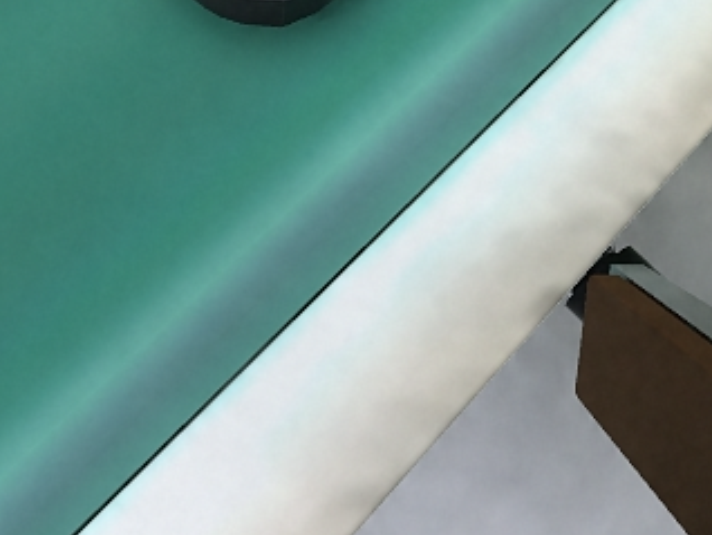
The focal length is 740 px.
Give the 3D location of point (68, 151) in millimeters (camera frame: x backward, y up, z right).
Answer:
(-147, 24, -60)

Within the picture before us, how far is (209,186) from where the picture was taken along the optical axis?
5.89 inches

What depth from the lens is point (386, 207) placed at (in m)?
0.154

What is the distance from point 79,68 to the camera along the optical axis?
151 mm

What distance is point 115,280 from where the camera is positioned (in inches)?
5.61

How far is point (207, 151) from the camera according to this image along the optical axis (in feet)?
0.496

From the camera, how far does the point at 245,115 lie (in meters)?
0.154

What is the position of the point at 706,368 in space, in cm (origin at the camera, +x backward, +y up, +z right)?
(-6.4, -0.8, 2.8)

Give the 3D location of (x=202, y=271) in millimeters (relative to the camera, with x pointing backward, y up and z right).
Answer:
(-146, 0, -31)

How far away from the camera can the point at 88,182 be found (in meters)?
0.146

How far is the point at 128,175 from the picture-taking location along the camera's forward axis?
147 millimetres

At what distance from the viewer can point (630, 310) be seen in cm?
7.6
